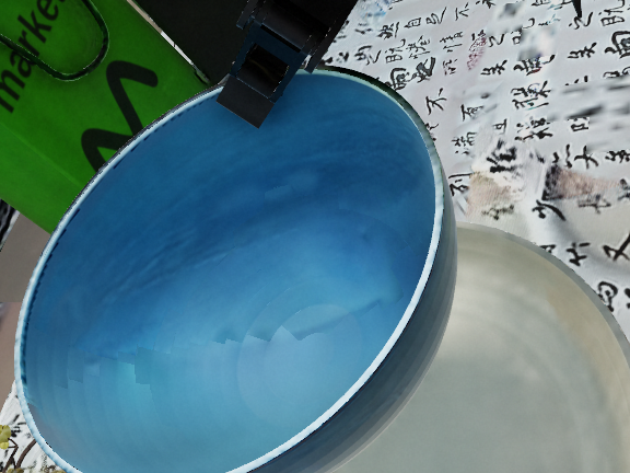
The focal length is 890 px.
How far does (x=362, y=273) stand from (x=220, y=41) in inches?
21.06

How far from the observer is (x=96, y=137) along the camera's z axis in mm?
704

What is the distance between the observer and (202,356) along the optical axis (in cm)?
33.0

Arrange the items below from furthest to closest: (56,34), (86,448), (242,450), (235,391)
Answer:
1. (56,34)
2. (235,391)
3. (242,450)
4. (86,448)

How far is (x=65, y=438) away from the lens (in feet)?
0.893

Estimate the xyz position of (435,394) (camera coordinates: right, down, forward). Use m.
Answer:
(0.047, 0.061, 0.343)

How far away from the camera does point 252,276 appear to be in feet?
1.122

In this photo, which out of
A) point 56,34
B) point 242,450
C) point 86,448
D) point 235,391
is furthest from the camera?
point 56,34

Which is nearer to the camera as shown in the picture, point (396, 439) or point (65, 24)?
point (396, 439)

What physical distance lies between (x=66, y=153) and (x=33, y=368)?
0.414 m

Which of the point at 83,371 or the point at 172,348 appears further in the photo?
the point at 172,348

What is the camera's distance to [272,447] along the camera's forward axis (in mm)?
296

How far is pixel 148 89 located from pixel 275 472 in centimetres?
58.3

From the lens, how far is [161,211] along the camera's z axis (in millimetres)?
337

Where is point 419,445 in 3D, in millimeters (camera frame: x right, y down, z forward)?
(40, 79, 335)

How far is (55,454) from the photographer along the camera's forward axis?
254 mm

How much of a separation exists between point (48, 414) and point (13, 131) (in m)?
0.407

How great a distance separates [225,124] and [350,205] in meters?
0.055

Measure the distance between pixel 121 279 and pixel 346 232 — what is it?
0.281 feet

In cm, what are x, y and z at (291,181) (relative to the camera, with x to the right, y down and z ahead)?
(-0.9, -2.1, 33.4)

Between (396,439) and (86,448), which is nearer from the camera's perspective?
(86,448)

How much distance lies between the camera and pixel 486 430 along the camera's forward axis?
0.324m

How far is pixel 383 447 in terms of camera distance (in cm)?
34.3
